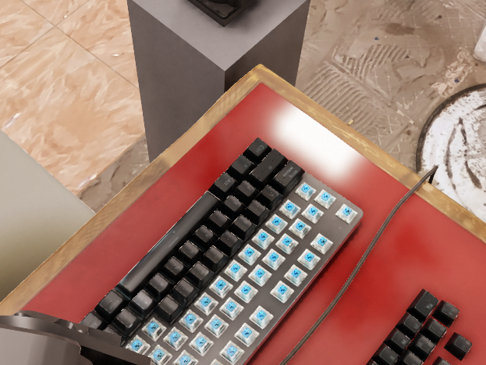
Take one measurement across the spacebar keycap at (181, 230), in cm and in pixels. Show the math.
Real size ≈ 11.5 cm
Endpoints: (122, 294), (214, 195)
Apparent size = √((214 − 122)² + (294 − 195)²) = 135 px
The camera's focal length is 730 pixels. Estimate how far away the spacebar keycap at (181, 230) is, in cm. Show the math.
Distance from the camera = focal length × real size ÷ apparent size = 730 × 11.5 ÷ 135 = 62.2 cm
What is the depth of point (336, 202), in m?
0.668
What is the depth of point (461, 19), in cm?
189.7
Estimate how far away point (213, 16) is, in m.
0.768
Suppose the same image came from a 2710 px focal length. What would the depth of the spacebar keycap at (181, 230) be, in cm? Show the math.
Distance from the camera = focal length × real size ÷ apparent size = 2710 × 11.5 ÷ 135 = 230.9 cm
